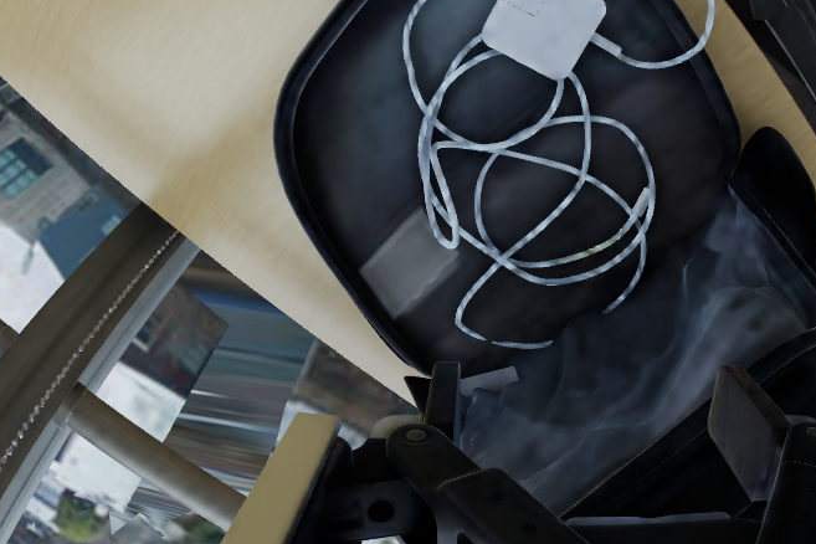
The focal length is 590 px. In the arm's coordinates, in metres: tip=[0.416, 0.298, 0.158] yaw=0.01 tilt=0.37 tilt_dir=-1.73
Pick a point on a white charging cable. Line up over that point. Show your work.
White charging cable: at (430, 114)
Going straight down, the gripper lands at: (566, 107)
Error right in the image ≈ -0.081 m
Error up in the image ≈ 0.000 m
Image right, in the arm's axes = (cos(yaw), sin(yaw)) = (cos(0.01), sin(0.01)) = (1.000, 0.010)
Image up, in the arm's axes = (-sin(yaw), cos(yaw)) = (-0.010, 1.000)
Move = error right × image right + error up × image up = -0.081 × (1.000, 0.010) + 0.000 × (-0.010, 1.000) = (-0.081, -0.001) m
Target = tip + move = (0.416, 0.298) + (-0.081, -0.001) = (0.335, 0.297) m
Length of the move = √((-0.081)² + (-0.001)²) = 0.081 m
Lined up to begin with (within 0.02 m)? 0.081 ≥ 0.02, so no
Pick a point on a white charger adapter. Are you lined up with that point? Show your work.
White charger adapter: at (529, 5)
Going straight down, the gripper lands at: (566, 107)
Error right in the image ≈ -0.026 m
Error up in the image ≈ 0.067 m
Image right, in the arm's axes = (cos(yaw), sin(yaw)) = (cos(0.01), sin(0.01)) = (1.000, 0.010)
Image up, in the arm's axes = (-sin(yaw), cos(yaw)) = (-0.010, 1.000)
Move = error right × image right + error up × image up = -0.026 × (1.000, 0.010) + 0.067 × (-0.010, 1.000) = (-0.027, 0.067) m
Target = tip + move = (0.416, 0.298) + (-0.027, 0.067) = (0.389, 0.365) m
Length of the move = √((-0.027)² + 0.067²) = 0.072 m
Lined up (within 0.02 m)? 0.072 ≥ 0.02, so no
